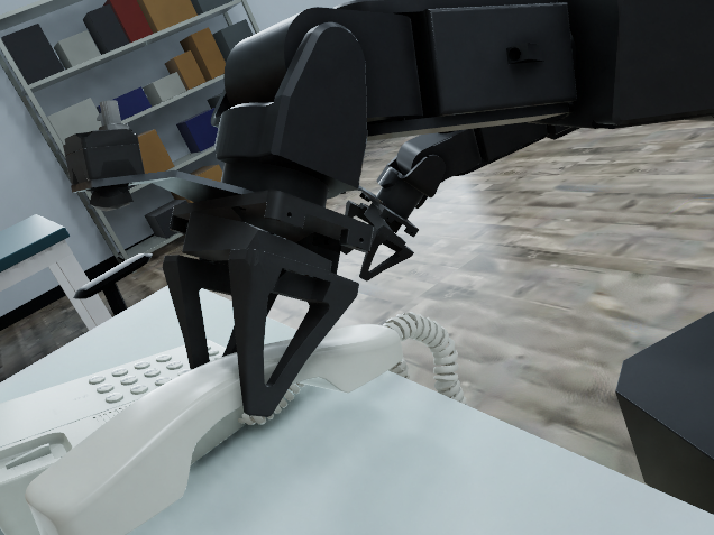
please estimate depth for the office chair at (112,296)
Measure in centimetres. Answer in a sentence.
The camera is 169.9cm from the office chair at (112,296).

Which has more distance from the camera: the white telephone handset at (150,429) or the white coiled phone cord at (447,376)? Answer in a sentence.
The white coiled phone cord is more distant.

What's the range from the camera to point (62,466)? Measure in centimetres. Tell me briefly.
Maybe 29.2cm.

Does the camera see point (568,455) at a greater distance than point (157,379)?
No

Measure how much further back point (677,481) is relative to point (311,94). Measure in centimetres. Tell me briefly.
About 74.9cm.

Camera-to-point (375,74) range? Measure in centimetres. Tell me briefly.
Looks like 36.8cm.

